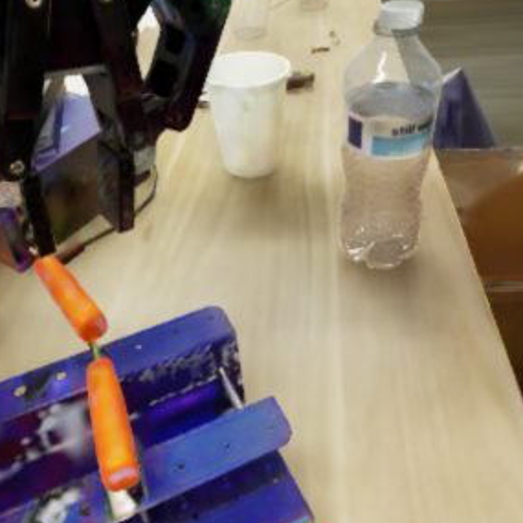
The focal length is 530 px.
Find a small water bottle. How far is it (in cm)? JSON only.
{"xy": [386, 213], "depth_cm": 39.0}
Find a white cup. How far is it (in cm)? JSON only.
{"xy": [257, 90], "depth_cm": 48.9}
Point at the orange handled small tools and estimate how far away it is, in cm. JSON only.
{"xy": [77, 305], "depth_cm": 23.9}
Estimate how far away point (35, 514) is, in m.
0.220
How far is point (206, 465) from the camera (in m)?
0.229
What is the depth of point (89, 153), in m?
0.494
